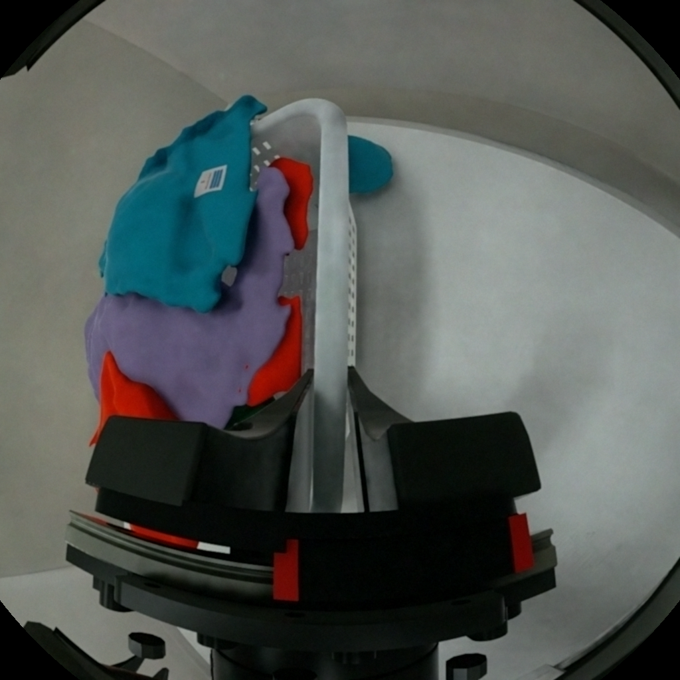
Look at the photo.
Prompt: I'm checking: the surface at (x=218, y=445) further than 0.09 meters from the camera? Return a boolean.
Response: False

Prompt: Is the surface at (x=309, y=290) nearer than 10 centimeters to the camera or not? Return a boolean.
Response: False

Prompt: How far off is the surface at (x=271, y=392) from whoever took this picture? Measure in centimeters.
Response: It's roughly 14.0 centimeters from the lens.

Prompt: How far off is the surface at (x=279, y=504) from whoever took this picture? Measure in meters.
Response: That's 0.071 meters.

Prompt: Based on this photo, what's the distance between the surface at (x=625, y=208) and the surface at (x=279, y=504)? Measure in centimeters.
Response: They're about 26.2 centimeters apart.

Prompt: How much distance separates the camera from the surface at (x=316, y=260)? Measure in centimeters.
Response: The surface at (x=316, y=260) sits about 24.4 centimeters away.

